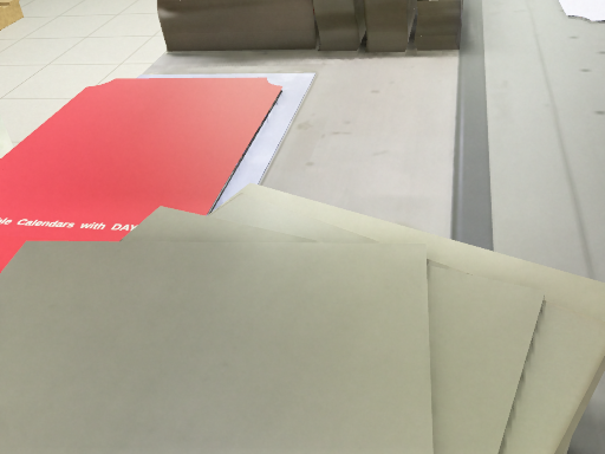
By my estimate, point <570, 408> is 17.6cm from the camera.
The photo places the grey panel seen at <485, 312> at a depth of 20.5cm.
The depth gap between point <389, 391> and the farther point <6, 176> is 28.3cm.
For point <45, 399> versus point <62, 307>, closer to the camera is point <45, 399>.
